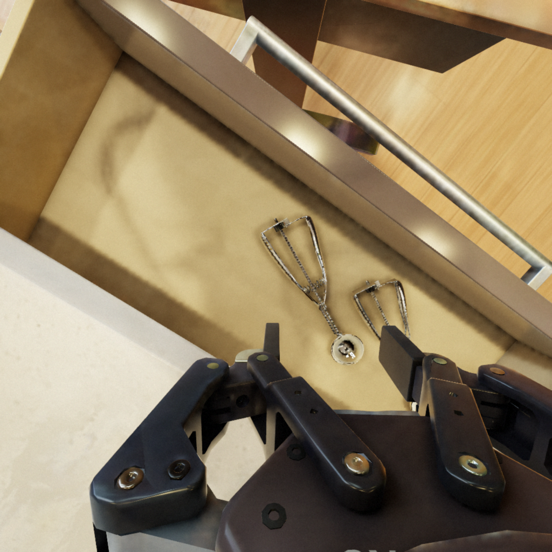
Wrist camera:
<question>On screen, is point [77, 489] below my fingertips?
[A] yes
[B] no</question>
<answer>A</answer>
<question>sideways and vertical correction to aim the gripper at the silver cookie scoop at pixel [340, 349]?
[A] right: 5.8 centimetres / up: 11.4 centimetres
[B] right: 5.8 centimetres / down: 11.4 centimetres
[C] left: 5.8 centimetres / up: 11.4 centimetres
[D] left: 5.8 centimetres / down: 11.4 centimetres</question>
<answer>B</answer>
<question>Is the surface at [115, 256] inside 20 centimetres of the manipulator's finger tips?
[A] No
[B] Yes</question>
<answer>A</answer>
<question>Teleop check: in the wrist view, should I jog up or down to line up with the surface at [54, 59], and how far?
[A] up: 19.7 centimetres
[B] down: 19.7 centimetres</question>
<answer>A</answer>
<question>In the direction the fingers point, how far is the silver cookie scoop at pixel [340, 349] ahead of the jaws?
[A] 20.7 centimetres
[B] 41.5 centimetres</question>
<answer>A</answer>
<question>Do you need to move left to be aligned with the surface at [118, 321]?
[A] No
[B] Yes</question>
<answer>B</answer>
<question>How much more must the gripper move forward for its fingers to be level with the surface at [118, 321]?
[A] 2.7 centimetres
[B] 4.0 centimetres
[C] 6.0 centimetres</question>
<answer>B</answer>
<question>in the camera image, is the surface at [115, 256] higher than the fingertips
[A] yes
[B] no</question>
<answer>A</answer>
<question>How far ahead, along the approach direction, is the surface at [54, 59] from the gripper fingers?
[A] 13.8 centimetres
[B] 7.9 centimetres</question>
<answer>A</answer>
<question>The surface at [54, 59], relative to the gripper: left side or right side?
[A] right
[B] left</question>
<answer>B</answer>
